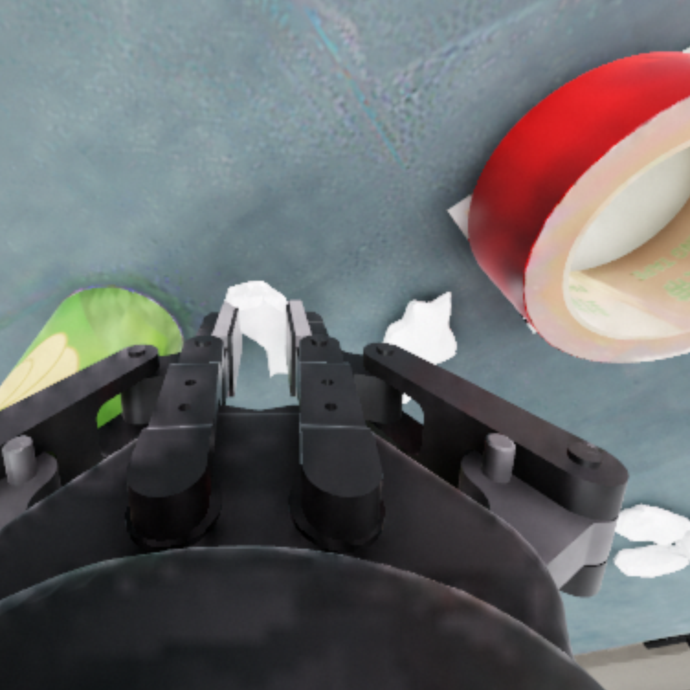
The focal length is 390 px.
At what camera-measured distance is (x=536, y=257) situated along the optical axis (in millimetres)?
140

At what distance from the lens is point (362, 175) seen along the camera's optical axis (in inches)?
6.07

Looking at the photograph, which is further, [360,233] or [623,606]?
[623,606]

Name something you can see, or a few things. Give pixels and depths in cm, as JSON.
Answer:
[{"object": "larger white paper scrap", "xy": [263, 329], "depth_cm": 15.0}]

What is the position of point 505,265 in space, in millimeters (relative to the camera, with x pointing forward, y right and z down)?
(156, 56, -34)

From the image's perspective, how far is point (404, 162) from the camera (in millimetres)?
154

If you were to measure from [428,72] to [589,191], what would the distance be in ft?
0.217

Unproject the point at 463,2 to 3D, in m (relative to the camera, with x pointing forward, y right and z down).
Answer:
(0.118, 0.039, -0.117)

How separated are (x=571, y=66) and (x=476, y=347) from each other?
139 mm

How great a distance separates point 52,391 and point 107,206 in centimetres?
9.8

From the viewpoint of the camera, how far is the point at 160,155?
0.130 m

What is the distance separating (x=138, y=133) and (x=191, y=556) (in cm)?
15.2

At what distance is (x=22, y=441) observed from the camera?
0.227 ft

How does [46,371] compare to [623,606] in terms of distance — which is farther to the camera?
[623,606]

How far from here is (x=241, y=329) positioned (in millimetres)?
150

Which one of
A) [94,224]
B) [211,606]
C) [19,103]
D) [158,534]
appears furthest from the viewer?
[94,224]

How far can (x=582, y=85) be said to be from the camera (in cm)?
13.6

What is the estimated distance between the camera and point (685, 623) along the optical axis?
601 millimetres
